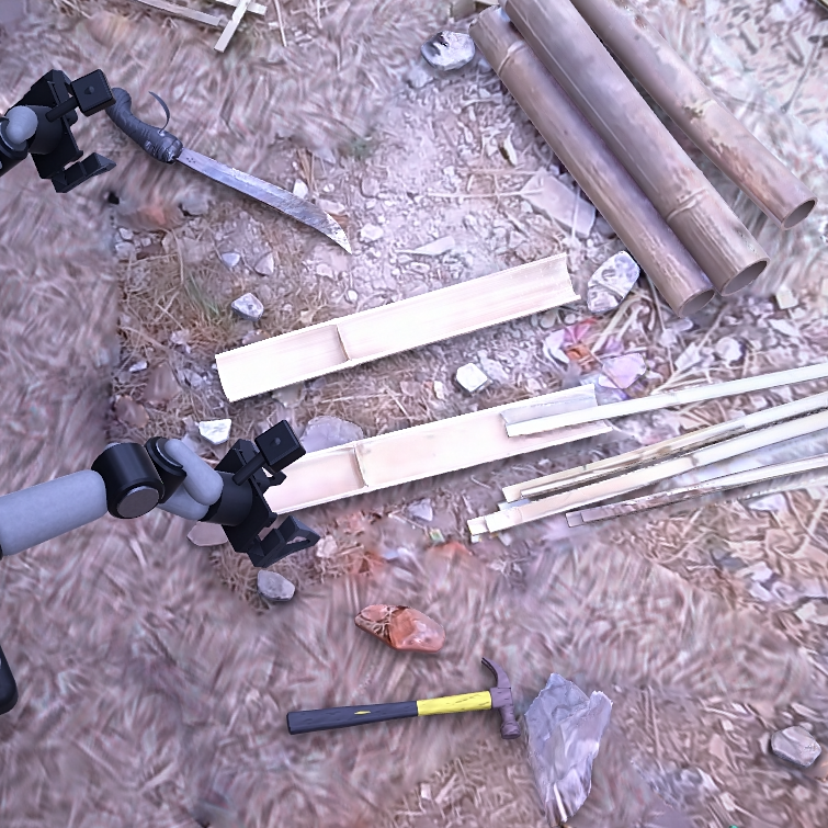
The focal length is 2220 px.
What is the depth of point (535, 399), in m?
2.99
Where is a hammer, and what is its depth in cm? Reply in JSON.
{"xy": [405, 710], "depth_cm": 280.4}
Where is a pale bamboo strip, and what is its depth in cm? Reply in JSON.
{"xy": [670, 401], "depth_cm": 301.7}
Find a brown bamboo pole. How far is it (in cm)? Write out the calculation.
Pixel: (660, 63)
Opposite edges: (674, 121), (708, 89)
Apparent span = sqrt((708 - 674)**2 + (121 - 89)**2) = 47 px
Physical span ~ 6.6 cm
Distance = focal length * physical span / apparent span = 2220 * 6.6 / 47 = 311.7 cm
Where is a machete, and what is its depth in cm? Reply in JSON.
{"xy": [162, 147], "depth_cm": 315.1}
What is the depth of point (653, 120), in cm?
307.6
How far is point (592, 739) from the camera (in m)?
2.71
